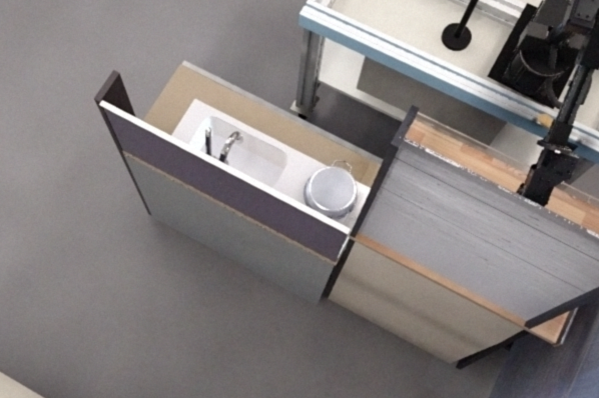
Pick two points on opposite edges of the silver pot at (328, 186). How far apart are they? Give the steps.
Real span ≈ 9.7 cm
Edges: (304, 199), (356, 184)
Span in the image = √((356 - 304)² + (199 - 184)²) = 54 px
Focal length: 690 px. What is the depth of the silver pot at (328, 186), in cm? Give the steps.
Depth = focal length · real span / span in the image = 690 · 9.7 / 54 = 123.9 cm
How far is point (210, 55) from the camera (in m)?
1.95
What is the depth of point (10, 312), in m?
1.74
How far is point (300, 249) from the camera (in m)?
1.38
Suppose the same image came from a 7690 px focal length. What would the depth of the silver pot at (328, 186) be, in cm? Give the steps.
Depth = focal length · real span / span in the image = 7690 · 9.7 / 54 = 1381.4 cm
